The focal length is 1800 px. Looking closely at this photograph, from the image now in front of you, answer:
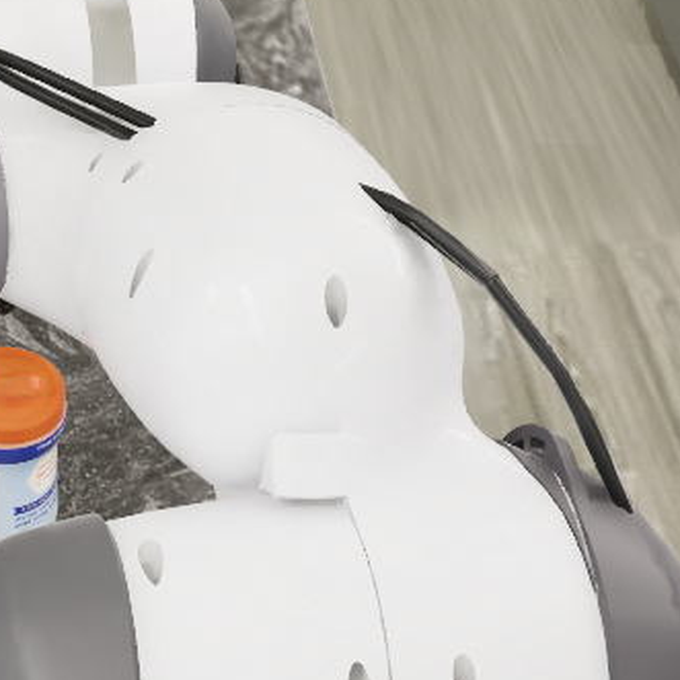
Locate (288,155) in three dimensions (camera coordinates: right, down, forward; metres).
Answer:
(-0.015, -0.054, 0.529)

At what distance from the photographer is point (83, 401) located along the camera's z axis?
1.332 m

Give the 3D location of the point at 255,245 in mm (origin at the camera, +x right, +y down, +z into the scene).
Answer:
(-23, -26, 491)

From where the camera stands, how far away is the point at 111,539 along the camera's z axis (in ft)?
1.542

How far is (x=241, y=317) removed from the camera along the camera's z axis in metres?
0.486

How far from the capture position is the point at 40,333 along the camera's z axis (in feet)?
4.514

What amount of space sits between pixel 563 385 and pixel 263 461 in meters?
0.086

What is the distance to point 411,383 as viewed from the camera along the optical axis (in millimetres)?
500

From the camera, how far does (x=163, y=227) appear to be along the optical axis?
51.8 cm

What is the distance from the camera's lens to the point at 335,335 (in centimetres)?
48.7

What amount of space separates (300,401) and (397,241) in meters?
0.053

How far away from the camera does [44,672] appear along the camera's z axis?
17.38 inches

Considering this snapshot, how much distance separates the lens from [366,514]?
0.486 m

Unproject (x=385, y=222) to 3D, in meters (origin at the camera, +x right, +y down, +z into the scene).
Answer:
(0.013, -0.033, 0.506)
